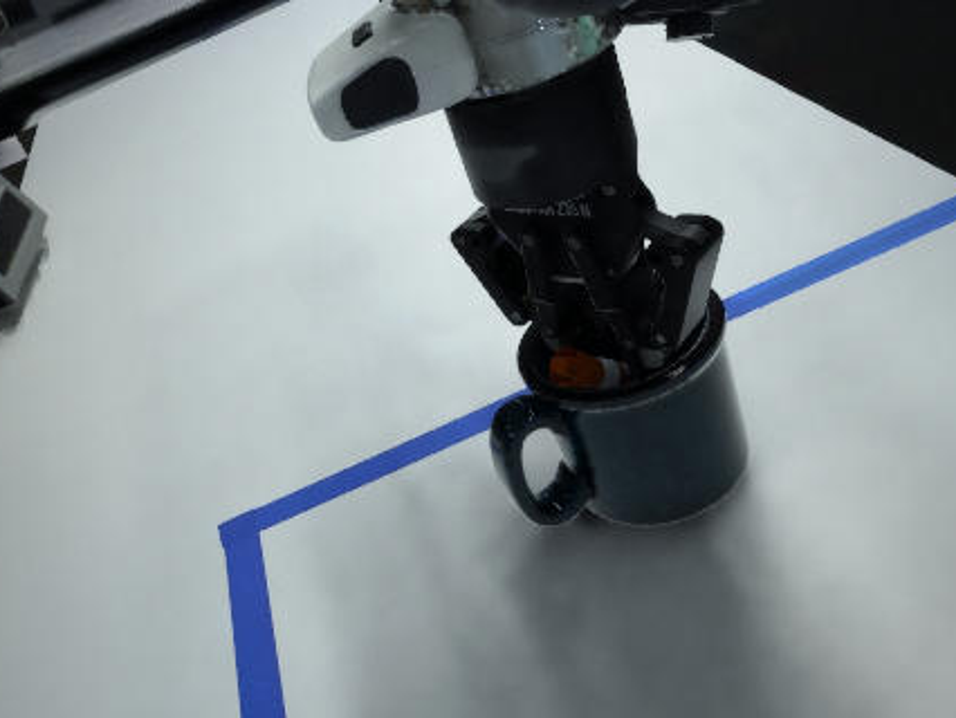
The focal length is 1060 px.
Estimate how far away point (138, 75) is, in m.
1.703
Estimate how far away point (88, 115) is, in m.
1.614
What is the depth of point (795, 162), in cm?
76.7
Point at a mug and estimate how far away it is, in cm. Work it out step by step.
Location: (627, 454)
Endpoints: (489, 445), (738, 396)
Span in pixels = sqrt((738 - 489)**2 + (445 - 396)**2) = 254 px
Real span ~ 12.4 cm
Depth = focal length * real span / span in pixels = 1060 * 12.4 / 254 = 51.7 cm
